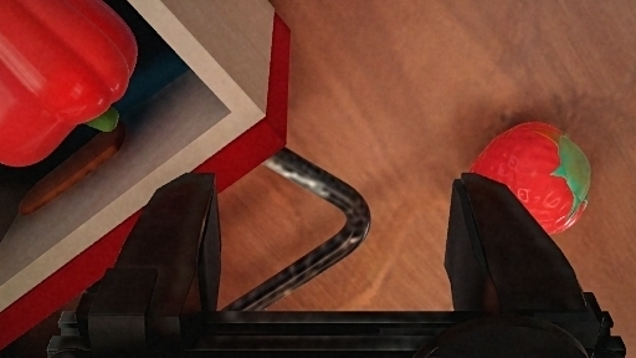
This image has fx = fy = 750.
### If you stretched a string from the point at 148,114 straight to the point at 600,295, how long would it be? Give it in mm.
I'd say 202 millimetres.

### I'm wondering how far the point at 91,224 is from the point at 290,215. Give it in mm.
About 111 millimetres.

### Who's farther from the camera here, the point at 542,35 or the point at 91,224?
The farther one is the point at 542,35.

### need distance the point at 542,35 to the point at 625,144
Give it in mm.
It's about 57 millimetres.

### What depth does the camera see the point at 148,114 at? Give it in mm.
I'd estimate 233 millimetres.

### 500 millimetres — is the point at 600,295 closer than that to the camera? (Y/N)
Y.

